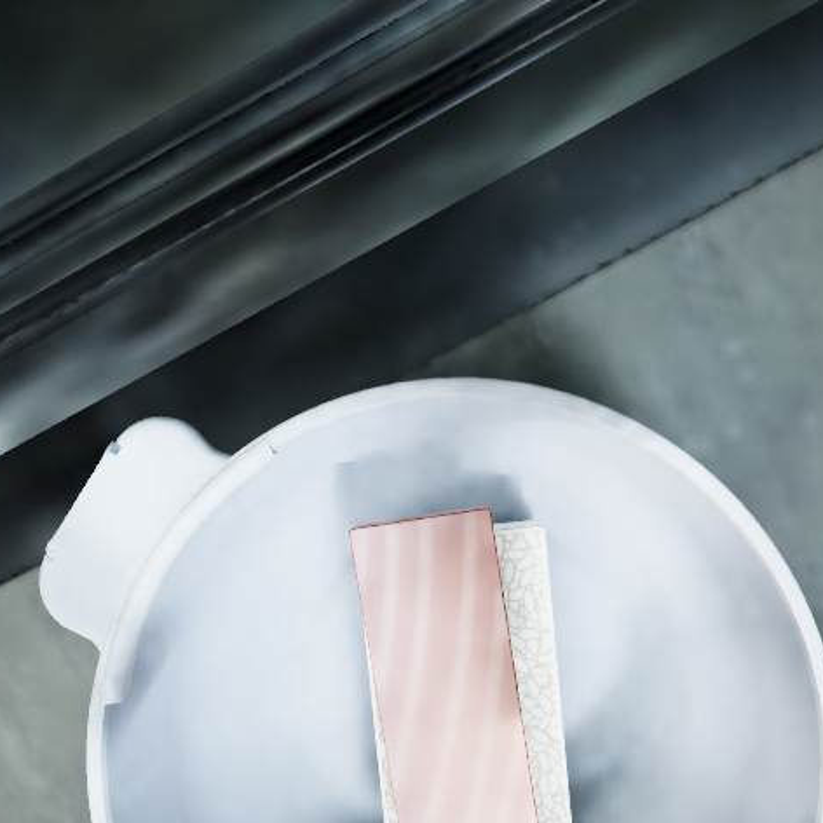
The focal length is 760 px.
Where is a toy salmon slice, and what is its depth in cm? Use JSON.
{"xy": [462, 808], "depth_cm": 13.2}
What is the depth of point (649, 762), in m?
0.16
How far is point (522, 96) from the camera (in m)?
0.17
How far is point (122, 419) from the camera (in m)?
0.18
